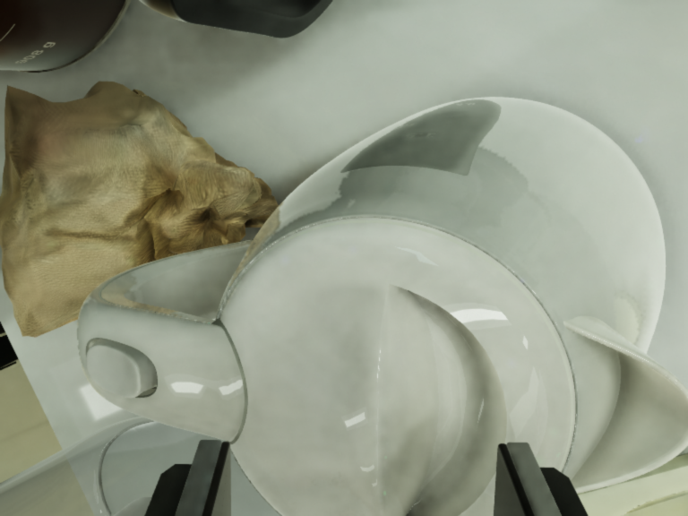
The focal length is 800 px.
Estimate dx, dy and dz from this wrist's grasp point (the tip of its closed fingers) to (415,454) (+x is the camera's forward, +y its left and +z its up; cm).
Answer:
(3.3, -1.5, -0.4)

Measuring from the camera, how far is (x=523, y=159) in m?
0.258

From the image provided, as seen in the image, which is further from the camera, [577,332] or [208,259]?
[208,259]

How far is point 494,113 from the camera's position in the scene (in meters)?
0.308

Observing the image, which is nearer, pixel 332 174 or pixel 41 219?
pixel 332 174

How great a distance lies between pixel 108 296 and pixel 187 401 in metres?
0.058

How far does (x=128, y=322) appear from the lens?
24.9 centimetres

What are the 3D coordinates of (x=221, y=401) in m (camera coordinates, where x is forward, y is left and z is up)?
(0.233, 0.036, -0.042)

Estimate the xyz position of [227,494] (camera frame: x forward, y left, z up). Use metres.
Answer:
(0.176, 0.025, -0.052)

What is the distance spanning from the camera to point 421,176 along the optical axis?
0.762 ft

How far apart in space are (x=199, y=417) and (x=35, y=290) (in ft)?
0.804

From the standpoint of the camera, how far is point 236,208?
41.2 cm

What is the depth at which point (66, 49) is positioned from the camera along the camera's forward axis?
0.449m

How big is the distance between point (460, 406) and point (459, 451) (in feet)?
0.044

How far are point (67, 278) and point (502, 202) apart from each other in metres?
0.283

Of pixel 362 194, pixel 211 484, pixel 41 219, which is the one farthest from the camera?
pixel 41 219

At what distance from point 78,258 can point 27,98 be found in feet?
0.311

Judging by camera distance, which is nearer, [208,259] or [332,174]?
[332,174]

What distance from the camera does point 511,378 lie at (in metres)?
0.204

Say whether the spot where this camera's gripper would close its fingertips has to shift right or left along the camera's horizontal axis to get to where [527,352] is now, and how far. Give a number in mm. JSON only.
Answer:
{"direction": "right", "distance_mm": 42}

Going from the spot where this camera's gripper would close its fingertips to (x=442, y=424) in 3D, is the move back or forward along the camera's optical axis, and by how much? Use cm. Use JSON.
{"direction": "forward", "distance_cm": 3.8}

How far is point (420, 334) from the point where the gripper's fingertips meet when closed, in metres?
0.045

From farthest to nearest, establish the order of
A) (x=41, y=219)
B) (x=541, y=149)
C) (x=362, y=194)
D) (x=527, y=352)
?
1. (x=41, y=219)
2. (x=541, y=149)
3. (x=362, y=194)
4. (x=527, y=352)

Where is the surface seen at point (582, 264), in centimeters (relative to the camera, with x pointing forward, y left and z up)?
(22.9, -6.8, -0.2)

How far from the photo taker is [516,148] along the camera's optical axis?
0.874 feet

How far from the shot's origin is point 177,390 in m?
0.240
